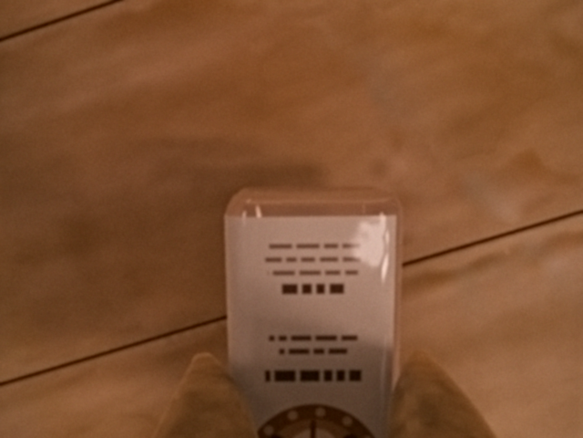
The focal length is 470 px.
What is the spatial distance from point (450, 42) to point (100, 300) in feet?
0.653

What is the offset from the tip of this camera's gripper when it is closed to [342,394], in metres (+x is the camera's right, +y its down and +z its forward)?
(0.009, -0.009, -0.042)

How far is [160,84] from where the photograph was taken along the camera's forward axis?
211 mm

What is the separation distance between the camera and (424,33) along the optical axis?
0.207 meters

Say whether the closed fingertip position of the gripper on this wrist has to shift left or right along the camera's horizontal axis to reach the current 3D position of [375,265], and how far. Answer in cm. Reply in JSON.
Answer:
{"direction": "right", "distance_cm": 1.8}

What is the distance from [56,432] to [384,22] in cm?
24.9

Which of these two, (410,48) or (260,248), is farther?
(410,48)

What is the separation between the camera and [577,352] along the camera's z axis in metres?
0.225

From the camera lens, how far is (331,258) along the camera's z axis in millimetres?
143

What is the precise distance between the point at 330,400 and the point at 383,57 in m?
0.144

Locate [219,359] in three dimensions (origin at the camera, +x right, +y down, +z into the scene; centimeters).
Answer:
(-3.5, 6.8, 22.8)

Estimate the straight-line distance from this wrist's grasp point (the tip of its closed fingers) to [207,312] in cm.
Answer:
6.2

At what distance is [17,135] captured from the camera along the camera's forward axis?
0.215 m

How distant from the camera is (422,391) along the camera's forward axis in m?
0.128

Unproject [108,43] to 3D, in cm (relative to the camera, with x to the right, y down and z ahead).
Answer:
(-8.1, -7.8, 20.9)

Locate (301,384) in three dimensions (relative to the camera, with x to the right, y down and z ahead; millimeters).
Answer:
(3, 52, 148)

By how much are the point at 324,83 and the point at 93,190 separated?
0.116m

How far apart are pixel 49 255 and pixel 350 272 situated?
15.3 cm

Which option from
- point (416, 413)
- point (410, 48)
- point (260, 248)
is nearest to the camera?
point (416, 413)

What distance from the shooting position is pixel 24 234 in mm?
221

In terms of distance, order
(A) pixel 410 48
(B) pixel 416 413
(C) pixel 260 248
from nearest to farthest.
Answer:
(B) pixel 416 413 → (C) pixel 260 248 → (A) pixel 410 48

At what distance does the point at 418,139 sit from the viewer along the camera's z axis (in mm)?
213

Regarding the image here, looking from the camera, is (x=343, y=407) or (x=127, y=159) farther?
(x=127, y=159)

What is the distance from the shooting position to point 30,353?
0.228 metres

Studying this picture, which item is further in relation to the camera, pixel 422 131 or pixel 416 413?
pixel 422 131

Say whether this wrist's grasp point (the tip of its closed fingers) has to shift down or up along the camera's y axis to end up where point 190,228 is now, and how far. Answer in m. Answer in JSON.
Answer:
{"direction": "up", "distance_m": 0.060}

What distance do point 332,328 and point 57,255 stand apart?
0.145 m
